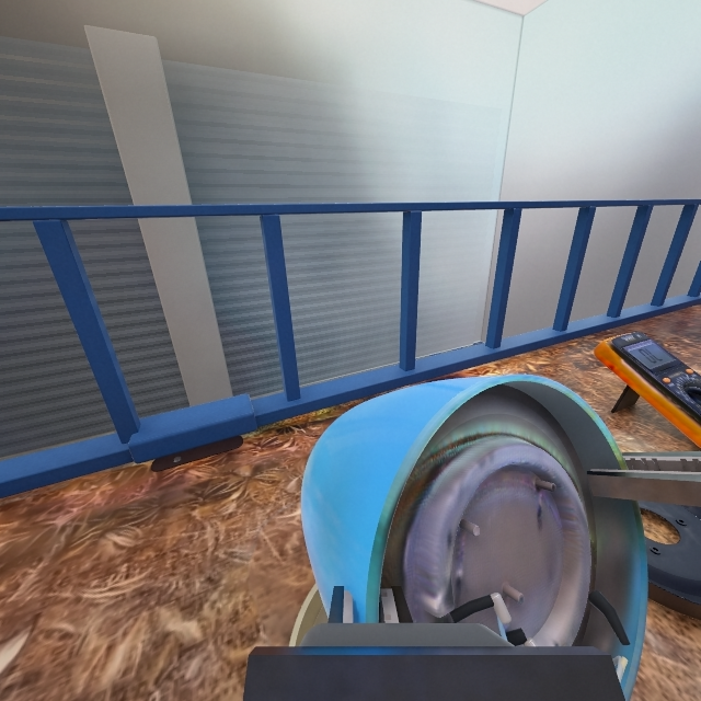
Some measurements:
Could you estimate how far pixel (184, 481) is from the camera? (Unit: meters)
0.361 m
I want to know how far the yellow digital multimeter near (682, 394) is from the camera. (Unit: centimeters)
37.5 cm
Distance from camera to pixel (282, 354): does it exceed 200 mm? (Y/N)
Y
